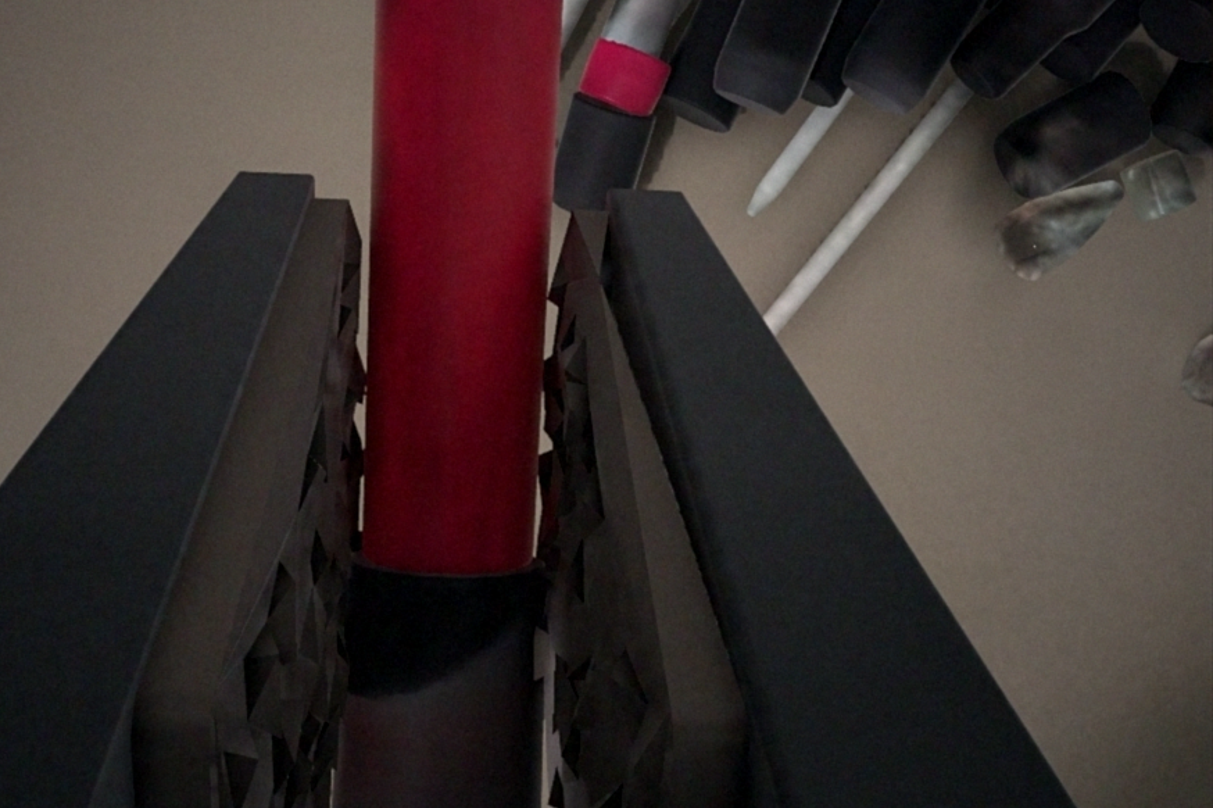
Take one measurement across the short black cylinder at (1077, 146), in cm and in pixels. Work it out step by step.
Actual size ~ 1.1 cm
Opposite edges: (1052, 98), (1092, 173)
Size in pixels = sqrt((1092 - 1052)**2 + (173 - 98)**2) = 85 px
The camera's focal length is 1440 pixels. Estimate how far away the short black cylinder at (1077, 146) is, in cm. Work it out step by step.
Distance from the camera = focal length * actual size / size in pixels = 1440 * 1.1 / 85 = 18.6 cm
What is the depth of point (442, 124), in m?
0.073
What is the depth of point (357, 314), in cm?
7.1
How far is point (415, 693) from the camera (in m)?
0.075
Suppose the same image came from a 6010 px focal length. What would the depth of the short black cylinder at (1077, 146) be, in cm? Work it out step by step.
Distance from the camera = focal length * actual size / size in pixels = 6010 * 1.1 / 85 = 77.8 cm
